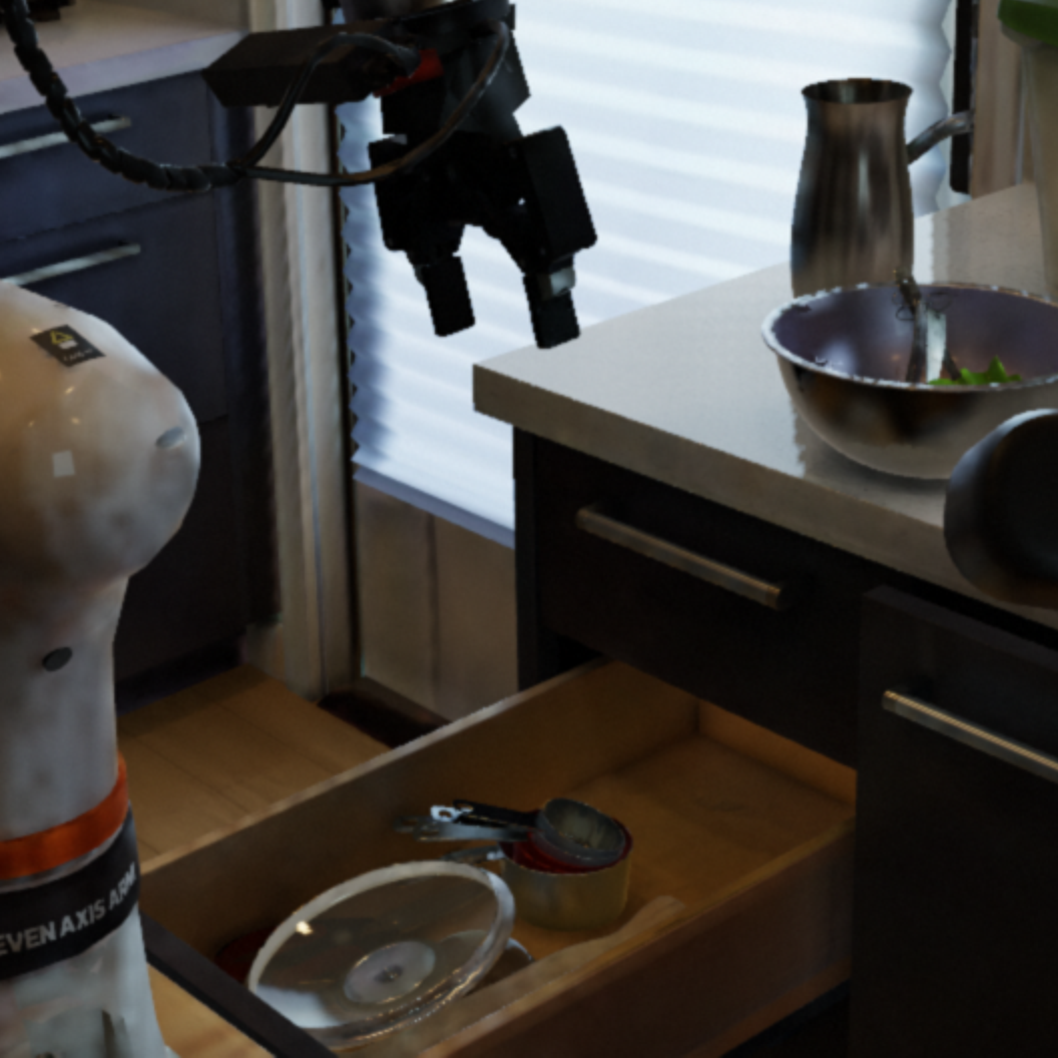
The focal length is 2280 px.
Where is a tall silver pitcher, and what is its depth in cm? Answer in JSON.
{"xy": [830, 213], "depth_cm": 159.9}
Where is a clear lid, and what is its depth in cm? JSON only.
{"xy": [431, 924], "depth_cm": 138.6}
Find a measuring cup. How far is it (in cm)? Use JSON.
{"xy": [570, 820], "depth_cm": 150.9}
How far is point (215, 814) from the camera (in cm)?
278.7
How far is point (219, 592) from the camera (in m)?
2.993
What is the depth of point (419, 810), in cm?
153.6
